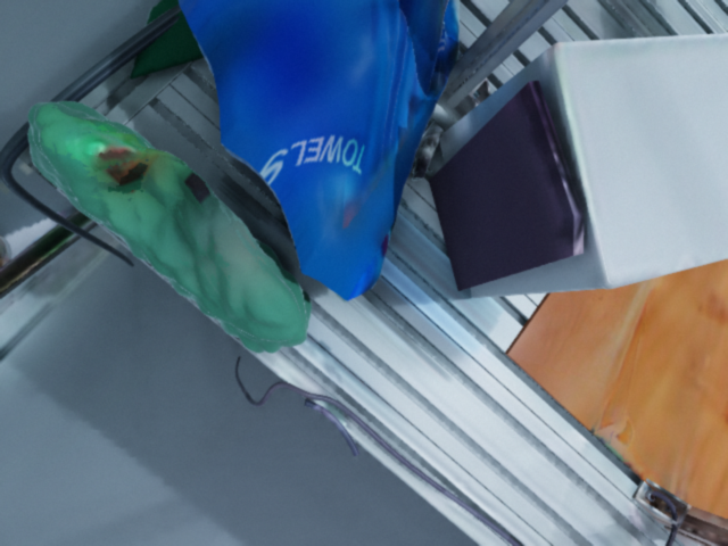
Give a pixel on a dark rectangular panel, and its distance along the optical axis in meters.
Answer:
[485, 216], 0.450 meters

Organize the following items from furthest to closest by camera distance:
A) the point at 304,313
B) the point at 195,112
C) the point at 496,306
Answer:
the point at 496,306
the point at 195,112
the point at 304,313

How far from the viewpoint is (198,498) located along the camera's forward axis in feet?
3.741

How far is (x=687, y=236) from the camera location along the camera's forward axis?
1.212 feet

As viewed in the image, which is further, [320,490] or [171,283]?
[320,490]

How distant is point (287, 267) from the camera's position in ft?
1.616

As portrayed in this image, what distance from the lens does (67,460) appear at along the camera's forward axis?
108.4 cm

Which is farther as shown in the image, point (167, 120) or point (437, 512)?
point (437, 512)

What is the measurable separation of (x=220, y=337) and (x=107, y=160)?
85.2cm

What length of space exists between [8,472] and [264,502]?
513 millimetres

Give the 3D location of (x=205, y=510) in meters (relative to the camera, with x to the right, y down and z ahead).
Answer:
(-0.341, 0.510, 1.141)

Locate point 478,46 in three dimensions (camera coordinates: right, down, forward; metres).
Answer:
(0.099, -0.197, 0.461)

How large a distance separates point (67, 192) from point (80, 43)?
96.7 centimetres

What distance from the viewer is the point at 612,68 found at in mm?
367

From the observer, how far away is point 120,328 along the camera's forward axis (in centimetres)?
113.4

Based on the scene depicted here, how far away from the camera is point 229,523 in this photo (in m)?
1.151

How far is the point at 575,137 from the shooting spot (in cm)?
35.4

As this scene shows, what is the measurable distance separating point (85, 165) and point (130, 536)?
0.997m
